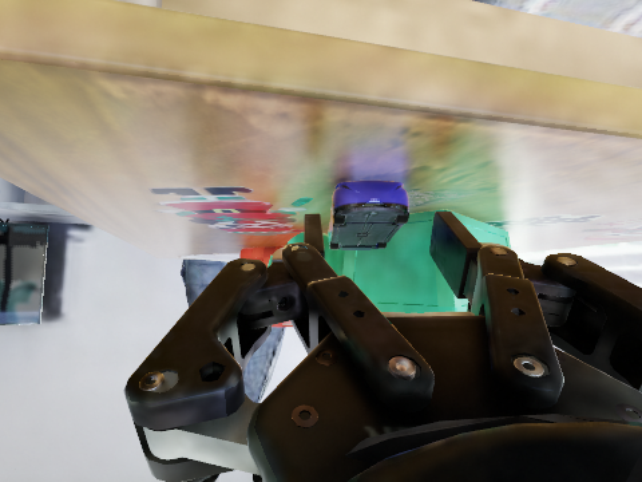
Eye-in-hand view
<question>Guess how far the toy car seen at (380, 218) is from the lens.
Options: 325 mm | 161 mm</question>
<answer>161 mm</answer>
<question>Pixel (245, 249) is less than 180 mm from camera, true?
Options: No | Yes</question>
<answer>No</answer>
<question>I'd like the distance from the camera to pixel (194, 352).
Options: 50 mm | 83 mm</question>
<answer>83 mm</answer>
<question>From this vantage point, how far off is pixel (519, 18)?
Options: 173 mm | 76 mm | 115 mm</question>
<answer>173 mm</answer>
